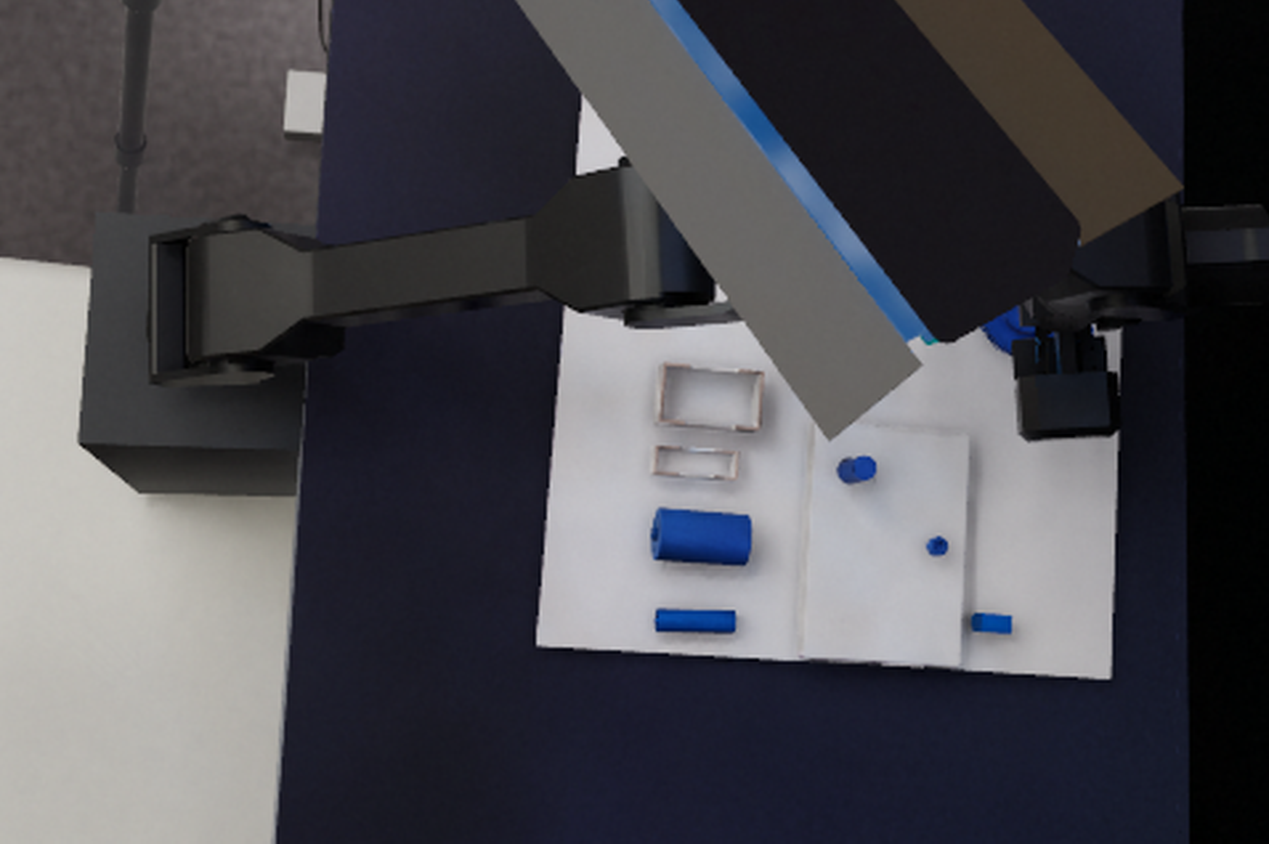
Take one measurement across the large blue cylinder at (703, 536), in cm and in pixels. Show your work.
Real size ≈ 6.2 cm
Edge pixels: (650, 533), (750, 540)
Size in the image = √((750 - 650)² + (540 - 533)²) = 100 px
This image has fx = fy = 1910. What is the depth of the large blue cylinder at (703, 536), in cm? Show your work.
Distance = focal length · real size / size in the image = 1910 · 6.2 / 100 = 118.4 cm
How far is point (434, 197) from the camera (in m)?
1.212
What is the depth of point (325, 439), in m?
1.169
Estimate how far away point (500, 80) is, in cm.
123.7
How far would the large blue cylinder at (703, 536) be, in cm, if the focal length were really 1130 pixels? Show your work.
Distance = focal length · real size / size in the image = 1130 · 6.2 / 100 = 70.1 cm
